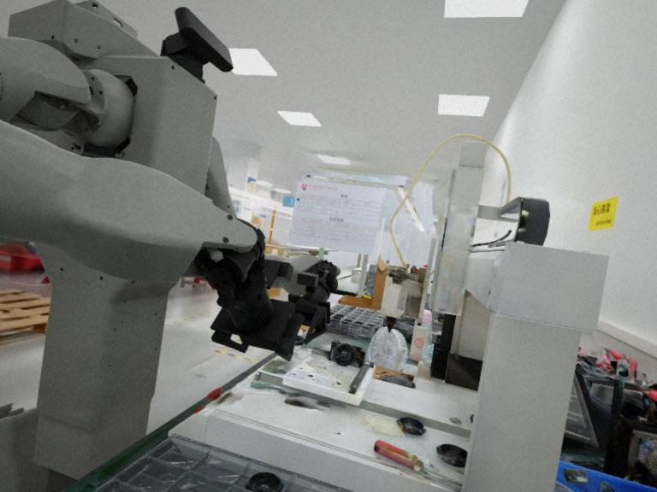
**How far from the camera would you say the spot at (25, 20) is?**
About 75.6 cm.

**How far does the spot at (496, 377) lie from the point of view of this shot?**
About 46.7 cm.

**What's the as-the-crow-flies distance from the white plate at pixel (314, 368) to the spot at (44, 427)?**
About 59.7 cm.

**Between the spot at (177, 224) and the white plate at pixel (314, 368), how much farther out is the latter?**
About 41.3 cm.

**For this image, determine the depth of the spot at (44, 427).**
About 79.5 cm.

